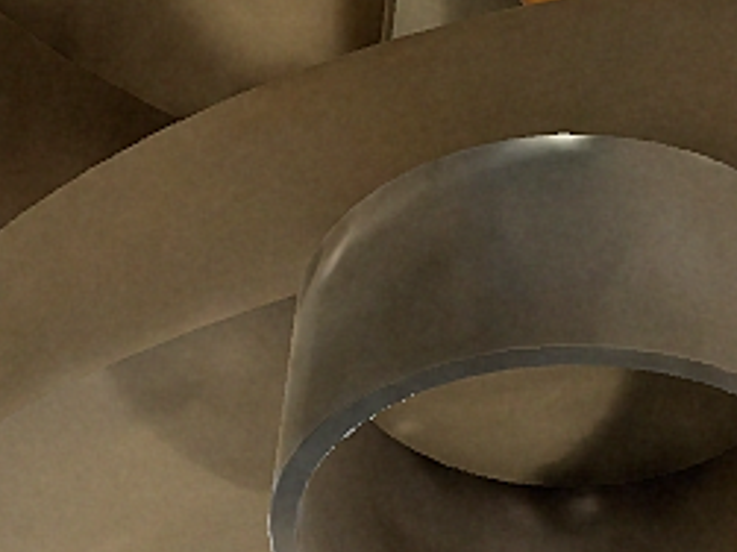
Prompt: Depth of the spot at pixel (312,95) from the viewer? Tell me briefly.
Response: Along the camera's viewing axis, the spot at pixel (312,95) is 8.7 in out.

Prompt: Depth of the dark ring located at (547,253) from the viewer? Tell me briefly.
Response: Along the camera's viewing axis, the dark ring located at (547,253) is 6.6 in out.

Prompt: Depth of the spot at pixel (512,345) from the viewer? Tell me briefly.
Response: Along the camera's viewing axis, the spot at pixel (512,345) is 6.3 in out.

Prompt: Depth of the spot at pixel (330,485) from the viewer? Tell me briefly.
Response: Along the camera's viewing axis, the spot at pixel (330,485) is 7.8 in out.

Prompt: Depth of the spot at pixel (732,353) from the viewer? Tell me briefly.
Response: Along the camera's viewing axis, the spot at pixel (732,353) is 6.4 in out.

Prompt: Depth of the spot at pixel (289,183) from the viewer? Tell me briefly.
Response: Along the camera's viewing axis, the spot at pixel (289,183) is 8.3 in out.

